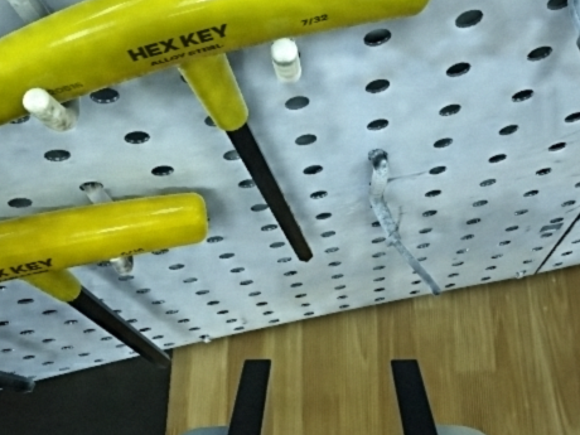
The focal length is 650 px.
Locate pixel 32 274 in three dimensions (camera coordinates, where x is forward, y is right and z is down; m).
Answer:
(0.226, -0.088, 0.019)

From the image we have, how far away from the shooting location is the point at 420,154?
250mm

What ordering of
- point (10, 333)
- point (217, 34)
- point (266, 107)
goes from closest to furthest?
point (217, 34) < point (266, 107) < point (10, 333)

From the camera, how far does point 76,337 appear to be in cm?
40.2

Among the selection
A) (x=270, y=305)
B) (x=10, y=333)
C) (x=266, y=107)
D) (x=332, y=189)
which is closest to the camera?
(x=266, y=107)

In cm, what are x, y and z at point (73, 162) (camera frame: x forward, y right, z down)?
(21.0, -6.9, -1.8)

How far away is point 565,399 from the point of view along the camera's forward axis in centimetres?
43.3

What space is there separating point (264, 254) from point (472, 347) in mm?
202

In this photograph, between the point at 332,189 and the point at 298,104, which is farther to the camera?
the point at 298,104

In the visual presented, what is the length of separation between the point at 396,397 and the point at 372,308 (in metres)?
0.32

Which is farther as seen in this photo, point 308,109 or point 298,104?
point 298,104

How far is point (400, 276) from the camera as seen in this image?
1.351 ft

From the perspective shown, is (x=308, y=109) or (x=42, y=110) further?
(x=308, y=109)

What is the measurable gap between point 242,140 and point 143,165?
5.9 centimetres

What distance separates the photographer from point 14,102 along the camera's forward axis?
0.14m

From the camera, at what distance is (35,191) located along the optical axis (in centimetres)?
22.3

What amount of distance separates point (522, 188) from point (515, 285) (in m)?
0.18

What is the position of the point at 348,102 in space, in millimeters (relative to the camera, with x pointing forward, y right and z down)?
(205, 19, -36)

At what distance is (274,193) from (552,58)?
0.10m

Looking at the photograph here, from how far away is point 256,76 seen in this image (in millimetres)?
182

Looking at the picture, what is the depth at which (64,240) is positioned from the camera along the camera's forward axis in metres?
0.22

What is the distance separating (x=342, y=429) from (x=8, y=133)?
1.081ft

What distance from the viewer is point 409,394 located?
0.15m
